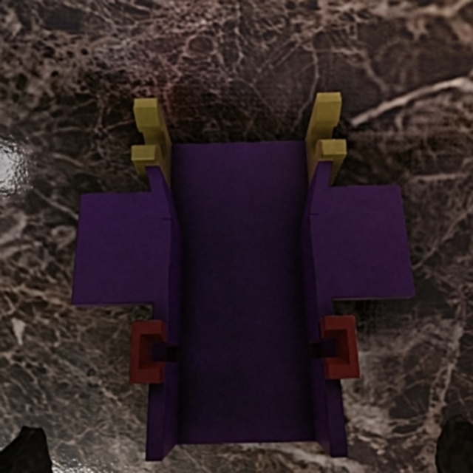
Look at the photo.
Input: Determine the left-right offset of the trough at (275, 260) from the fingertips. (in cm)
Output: Right: 1.1 cm
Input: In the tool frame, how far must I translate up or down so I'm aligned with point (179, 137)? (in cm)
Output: Up: 4.5 cm
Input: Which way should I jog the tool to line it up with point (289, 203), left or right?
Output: Right
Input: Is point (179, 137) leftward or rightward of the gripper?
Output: Left
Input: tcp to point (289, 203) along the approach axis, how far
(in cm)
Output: Around 6.4 cm
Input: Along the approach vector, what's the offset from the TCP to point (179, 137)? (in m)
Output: Around 0.085 m
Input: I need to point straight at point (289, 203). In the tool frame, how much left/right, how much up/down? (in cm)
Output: Right: 1.6 cm, then up: 3.0 cm
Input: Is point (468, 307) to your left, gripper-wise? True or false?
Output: False
